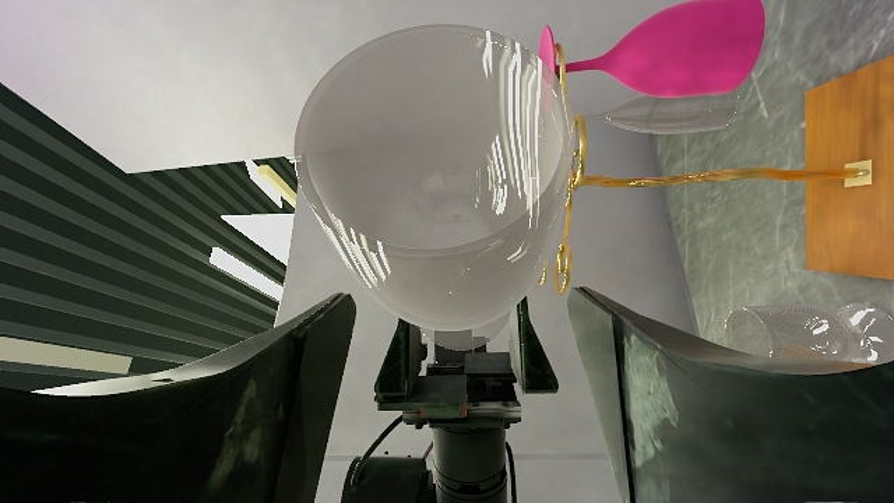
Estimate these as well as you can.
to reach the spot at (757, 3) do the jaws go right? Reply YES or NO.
YES
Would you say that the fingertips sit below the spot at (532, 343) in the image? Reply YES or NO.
NO.
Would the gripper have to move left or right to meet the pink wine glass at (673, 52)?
For the pink wine glass at (673, 52), it's right.
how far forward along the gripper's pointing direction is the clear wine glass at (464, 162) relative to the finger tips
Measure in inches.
1.6 inches from the fingertips.
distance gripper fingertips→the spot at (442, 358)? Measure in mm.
About 237 millimeters from the spot at (442, 358).
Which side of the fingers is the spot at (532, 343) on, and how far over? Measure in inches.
2.0 inches to the right.
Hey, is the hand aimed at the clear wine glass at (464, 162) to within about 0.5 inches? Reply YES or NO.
NO
